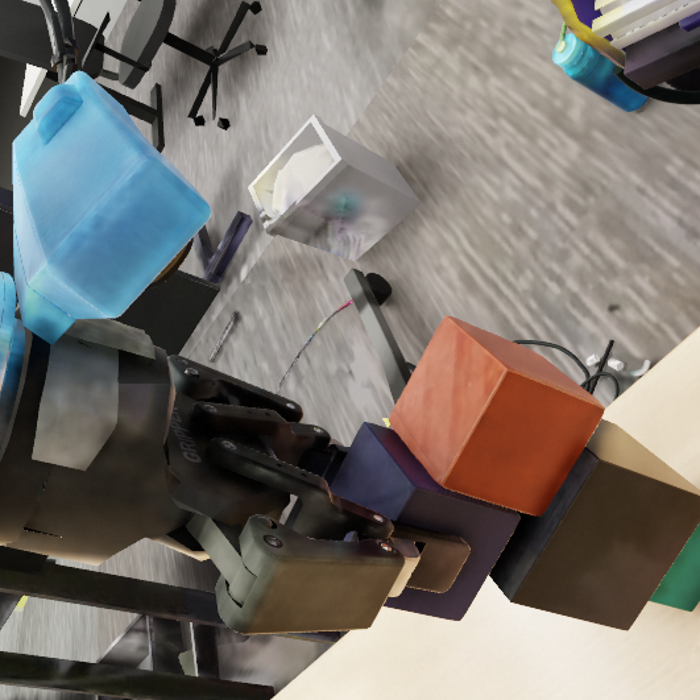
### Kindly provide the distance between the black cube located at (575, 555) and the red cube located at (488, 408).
about 0.079 m

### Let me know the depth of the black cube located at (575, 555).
about 0.367 m

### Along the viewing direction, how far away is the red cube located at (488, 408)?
about 0.332 m

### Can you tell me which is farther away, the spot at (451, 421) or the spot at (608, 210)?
the spot at (608, 210)

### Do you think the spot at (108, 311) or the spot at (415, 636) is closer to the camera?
the spot at (108, 311)

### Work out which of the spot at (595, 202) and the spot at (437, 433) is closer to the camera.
the spot at (437, 433)

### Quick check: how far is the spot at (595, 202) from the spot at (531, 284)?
about 0.230 m

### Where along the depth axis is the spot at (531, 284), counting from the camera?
about 2.179 m

